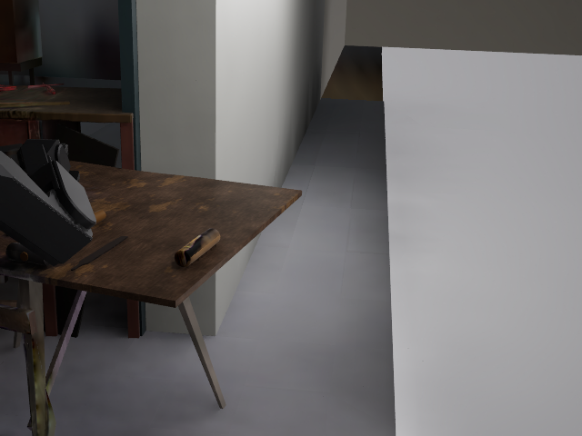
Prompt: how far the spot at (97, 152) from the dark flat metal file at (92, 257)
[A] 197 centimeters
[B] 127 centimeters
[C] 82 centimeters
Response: C

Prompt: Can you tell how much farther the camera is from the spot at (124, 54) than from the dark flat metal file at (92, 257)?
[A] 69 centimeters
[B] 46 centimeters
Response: A

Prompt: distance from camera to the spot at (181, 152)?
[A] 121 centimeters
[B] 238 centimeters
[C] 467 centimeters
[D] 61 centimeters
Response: B

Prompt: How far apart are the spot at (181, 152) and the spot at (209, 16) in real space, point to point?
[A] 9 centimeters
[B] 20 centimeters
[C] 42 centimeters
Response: C

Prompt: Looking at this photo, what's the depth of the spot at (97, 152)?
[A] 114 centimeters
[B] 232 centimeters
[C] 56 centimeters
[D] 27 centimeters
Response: B

